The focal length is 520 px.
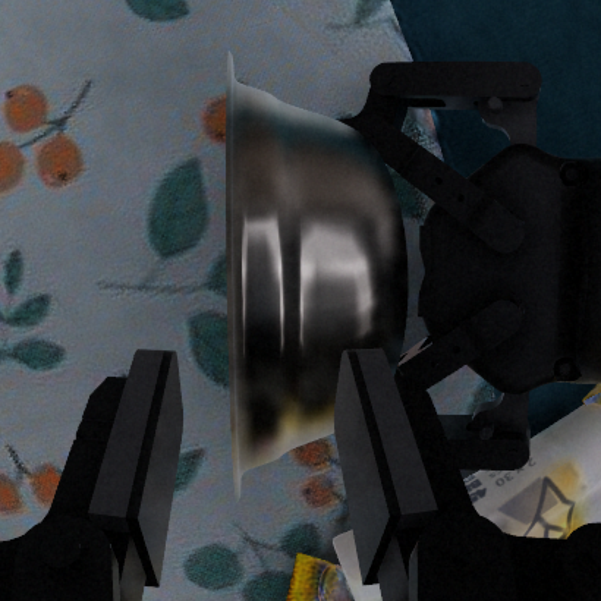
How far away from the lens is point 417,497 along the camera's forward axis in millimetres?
66

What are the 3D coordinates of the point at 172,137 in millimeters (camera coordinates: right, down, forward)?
(-55, -70, 212)

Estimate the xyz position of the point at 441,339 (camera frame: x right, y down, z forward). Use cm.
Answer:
(4.6, 1.4, 16.7)

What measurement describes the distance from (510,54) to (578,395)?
194mm

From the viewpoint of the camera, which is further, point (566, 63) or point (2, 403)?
point (566, 63)

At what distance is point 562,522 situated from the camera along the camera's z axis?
23.9 cm

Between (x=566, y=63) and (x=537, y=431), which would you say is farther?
(x=537, y=431)

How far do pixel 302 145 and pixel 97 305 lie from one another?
139mm

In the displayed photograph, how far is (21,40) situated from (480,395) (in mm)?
281

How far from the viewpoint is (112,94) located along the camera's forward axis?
0.20 m

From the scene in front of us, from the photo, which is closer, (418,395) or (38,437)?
(418,395)

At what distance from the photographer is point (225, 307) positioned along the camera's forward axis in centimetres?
22.8

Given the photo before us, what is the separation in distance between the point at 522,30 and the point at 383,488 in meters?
0.26

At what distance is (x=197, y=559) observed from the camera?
245 millimetres

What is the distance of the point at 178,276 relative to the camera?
22.2cm

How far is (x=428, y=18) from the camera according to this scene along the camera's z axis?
226mm

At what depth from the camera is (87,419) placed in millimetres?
79

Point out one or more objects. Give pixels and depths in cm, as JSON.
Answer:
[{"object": "steel bowl", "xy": [304, 210], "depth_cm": 11.0}]
